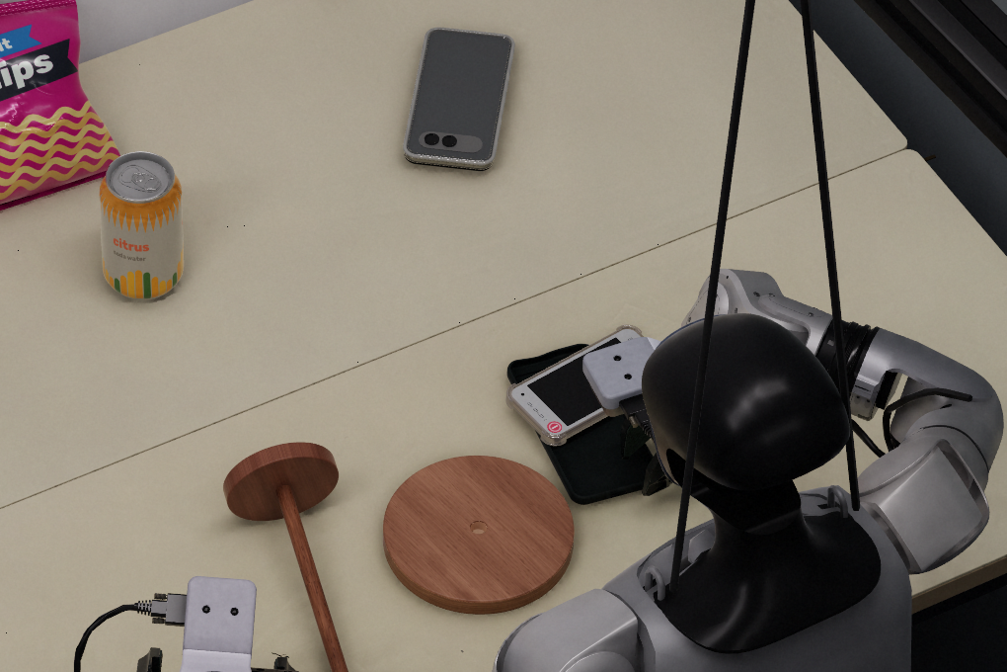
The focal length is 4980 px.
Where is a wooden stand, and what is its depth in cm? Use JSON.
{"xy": [256, 483], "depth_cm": 375.5}
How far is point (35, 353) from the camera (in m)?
3.923
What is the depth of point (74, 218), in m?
4.022
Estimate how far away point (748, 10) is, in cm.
288.5
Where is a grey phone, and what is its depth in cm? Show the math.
Position in the image: (459, 89)
Edge pixels: (413, 89), (504, 106)
Size in the image = √((504 − 413)² + (106 − 89)²) = 93 px
Physical size ≈ 7.6 cm
Depth = focal length × physical size ÷ size in the image = 4980 × 7.6 ÷ 93 = 407.0 cm
